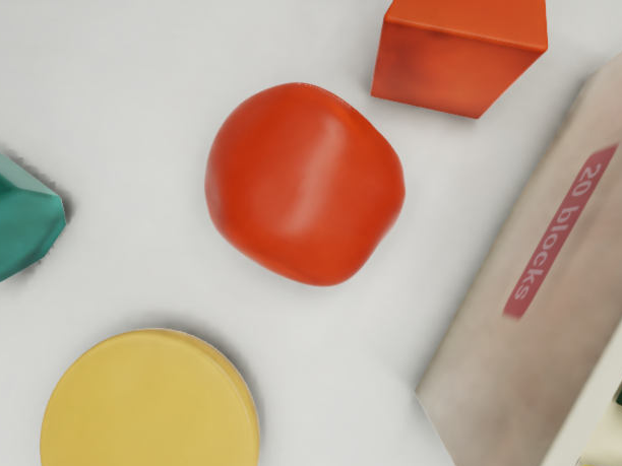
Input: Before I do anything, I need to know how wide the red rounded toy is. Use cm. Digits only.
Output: 5.2
